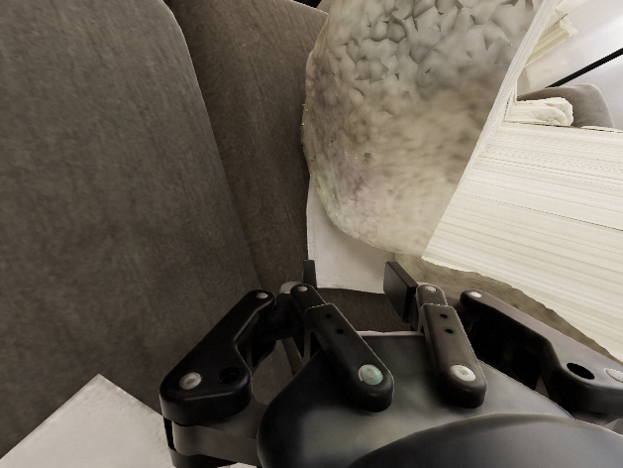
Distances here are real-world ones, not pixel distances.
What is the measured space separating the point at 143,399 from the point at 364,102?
22.7 cm

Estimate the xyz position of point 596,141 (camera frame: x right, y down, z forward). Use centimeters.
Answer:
(39.8, -12.9, 35.7)

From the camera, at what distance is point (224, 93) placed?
0.237 m

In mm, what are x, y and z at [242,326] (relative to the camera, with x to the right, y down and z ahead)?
(-25, 33, 93)

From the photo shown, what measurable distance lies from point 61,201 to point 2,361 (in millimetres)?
84

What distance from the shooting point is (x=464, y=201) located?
29.1 cm

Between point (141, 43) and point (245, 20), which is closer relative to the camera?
point (141, 43)

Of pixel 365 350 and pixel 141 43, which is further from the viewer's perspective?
pixel 141 43

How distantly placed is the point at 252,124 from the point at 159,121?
81 mm

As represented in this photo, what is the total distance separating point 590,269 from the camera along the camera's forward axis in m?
0.211

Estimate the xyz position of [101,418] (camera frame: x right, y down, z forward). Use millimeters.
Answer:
(-122, 107, 150)

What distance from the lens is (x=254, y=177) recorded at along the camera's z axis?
0.246 metres

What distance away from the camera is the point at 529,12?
99mm

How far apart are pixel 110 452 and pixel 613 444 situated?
219 millimetres

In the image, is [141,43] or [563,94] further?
[563,94]

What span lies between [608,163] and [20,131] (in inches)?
21.76

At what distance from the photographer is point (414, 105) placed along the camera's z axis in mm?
133

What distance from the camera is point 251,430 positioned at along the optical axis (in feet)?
0.217

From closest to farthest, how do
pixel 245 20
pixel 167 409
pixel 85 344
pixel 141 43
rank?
1. pixel 167 409
2. pixel 85 344
3. pixel 141 43
4. pixel 245 20

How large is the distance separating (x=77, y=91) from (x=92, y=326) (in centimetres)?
14.0

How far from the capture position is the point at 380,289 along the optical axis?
301 mm

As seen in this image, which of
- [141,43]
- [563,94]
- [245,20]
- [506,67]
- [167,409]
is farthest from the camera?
[563,94]

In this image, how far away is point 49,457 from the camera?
135 mm
